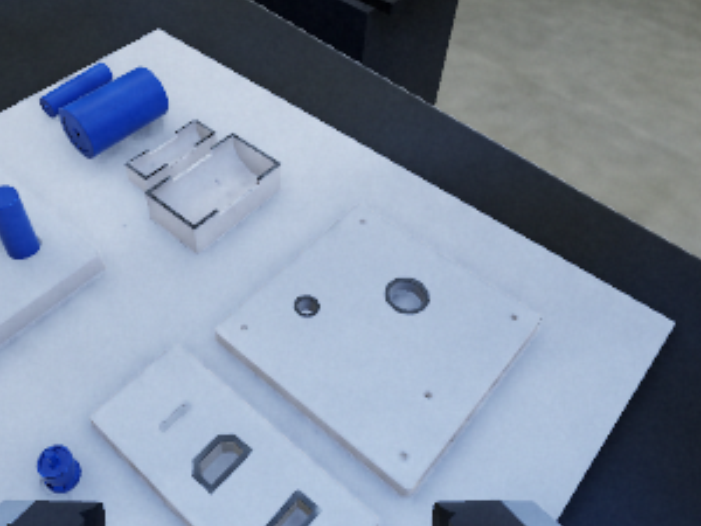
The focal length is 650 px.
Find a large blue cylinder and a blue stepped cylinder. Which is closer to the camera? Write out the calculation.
Large blue cylinder: pixel (92, 129), depth ≈ 37.2 cm
Blue stepped cylinder: pixel (52, 464), depth ≈ 25.5 cm
Depths: 25.5 < 37.2
Answer: blue stepped cylinder
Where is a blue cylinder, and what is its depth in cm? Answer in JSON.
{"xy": [17, 241], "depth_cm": 31.6}
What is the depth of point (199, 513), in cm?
25.0
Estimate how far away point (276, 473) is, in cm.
26.0
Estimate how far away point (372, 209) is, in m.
0.37
